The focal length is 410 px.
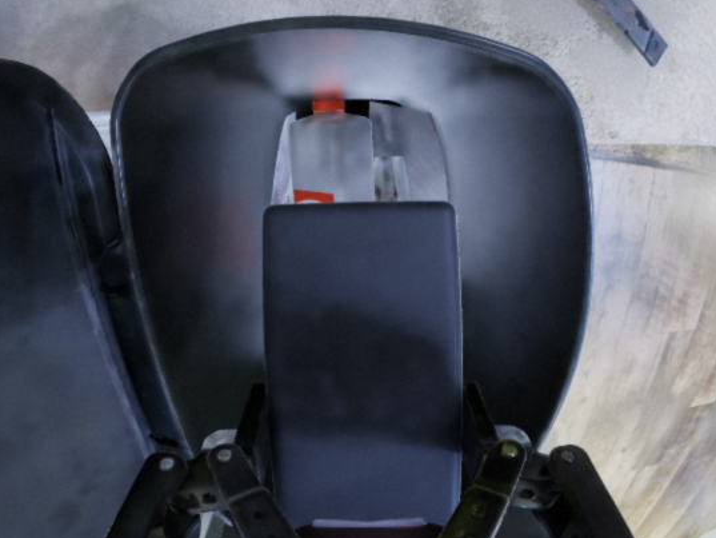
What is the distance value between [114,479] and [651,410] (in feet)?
4.55

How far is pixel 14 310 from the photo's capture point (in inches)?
6.43

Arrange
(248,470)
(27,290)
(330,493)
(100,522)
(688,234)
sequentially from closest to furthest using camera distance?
(248,470) → (330,493) → (27,290) → (100,522) → (688,234)

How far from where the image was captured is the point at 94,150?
187 millimetres

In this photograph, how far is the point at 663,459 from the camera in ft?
3.63

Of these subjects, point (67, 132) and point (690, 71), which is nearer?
point (67, 132)

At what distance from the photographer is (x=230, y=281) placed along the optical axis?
0.35 metres

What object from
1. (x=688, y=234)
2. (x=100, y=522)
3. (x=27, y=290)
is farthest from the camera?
(x=688, y=234)

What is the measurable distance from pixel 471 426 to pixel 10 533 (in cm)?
27.3

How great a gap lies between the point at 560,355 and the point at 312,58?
0.24m

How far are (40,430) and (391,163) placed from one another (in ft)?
1.90

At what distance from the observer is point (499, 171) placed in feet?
0.98

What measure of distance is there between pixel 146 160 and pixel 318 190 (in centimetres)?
29.4

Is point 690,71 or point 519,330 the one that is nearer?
point 519,330

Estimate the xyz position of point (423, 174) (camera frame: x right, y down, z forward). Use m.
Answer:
(0.091, -0.131, 0.550)

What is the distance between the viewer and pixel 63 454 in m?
0.20

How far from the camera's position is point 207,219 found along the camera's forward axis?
0.30 metres

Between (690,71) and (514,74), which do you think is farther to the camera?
(690,71)

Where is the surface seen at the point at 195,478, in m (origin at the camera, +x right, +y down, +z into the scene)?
(-0.051, 0.065, 0.109)

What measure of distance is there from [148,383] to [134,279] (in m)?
0.08

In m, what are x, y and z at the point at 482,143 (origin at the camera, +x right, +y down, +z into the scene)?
(0.104, -0.105, 0.320)

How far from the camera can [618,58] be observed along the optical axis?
66.3 cm

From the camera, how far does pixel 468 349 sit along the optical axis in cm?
41.1
